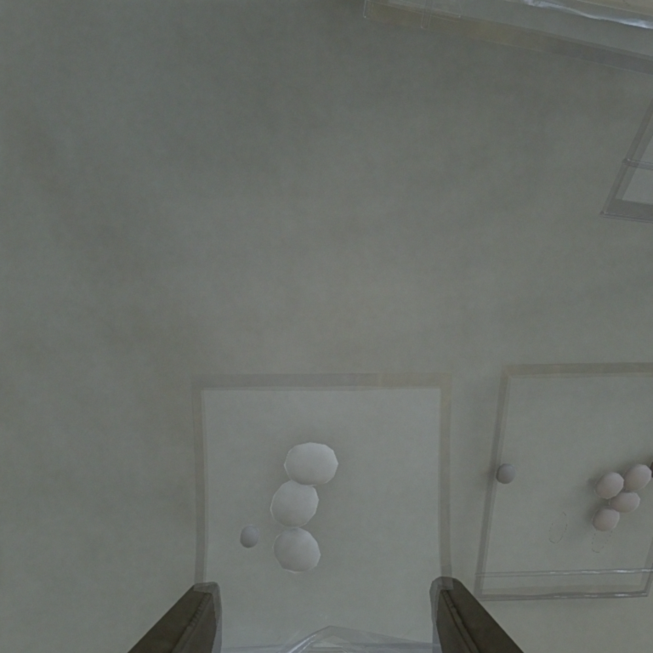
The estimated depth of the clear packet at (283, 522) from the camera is 7.7 cm.
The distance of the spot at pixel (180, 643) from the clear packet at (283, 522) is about 2.2 cm.
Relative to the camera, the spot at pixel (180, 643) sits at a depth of 6.7 cm.
